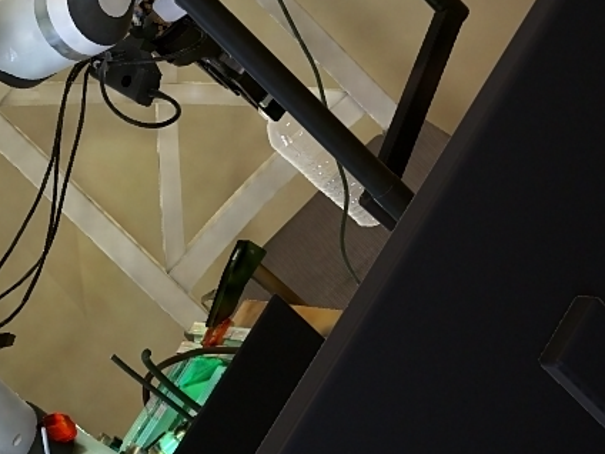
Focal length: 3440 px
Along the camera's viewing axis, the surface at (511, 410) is 2.39 m out.
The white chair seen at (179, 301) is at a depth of 3.98 m.
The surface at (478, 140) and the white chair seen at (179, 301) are 1.65 m apart.
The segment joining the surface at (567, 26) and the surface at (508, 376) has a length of 0.25 m.
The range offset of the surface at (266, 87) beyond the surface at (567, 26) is 0.57 m.
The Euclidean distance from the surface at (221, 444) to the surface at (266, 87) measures 0.31 m.
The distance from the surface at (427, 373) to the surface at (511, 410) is 0.08 m.
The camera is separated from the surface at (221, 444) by 2.95 m.
